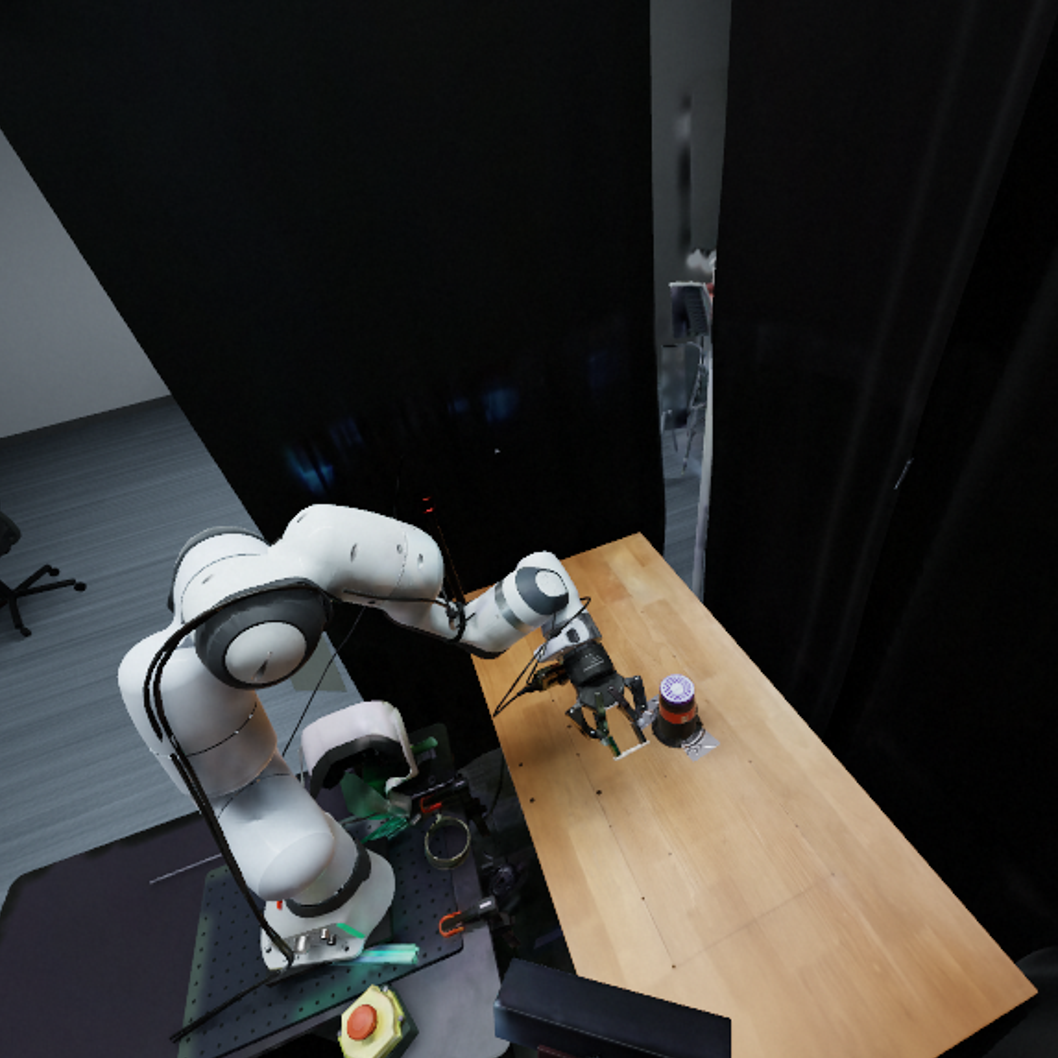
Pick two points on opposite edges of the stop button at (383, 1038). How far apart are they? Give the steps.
Real size ~ 10.3 cm
Opposite edges: (351, 1006), (401, 1056)
Apparent size = sqrt((401 - 351)**2 + (1056 - 1006)**2) = 71 px
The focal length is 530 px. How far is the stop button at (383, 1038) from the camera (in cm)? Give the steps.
Distance = focal length * real size / apparent size = 530 * 10.3 / 71 = 76.9 cm
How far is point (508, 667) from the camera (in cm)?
130.3
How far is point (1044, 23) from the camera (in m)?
0.55
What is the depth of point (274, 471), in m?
1.13
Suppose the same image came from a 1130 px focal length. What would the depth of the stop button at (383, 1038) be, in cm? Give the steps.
Distance = focal length * real size / apparent size = 1130 * 10.3 / 71 = 163.9 cm
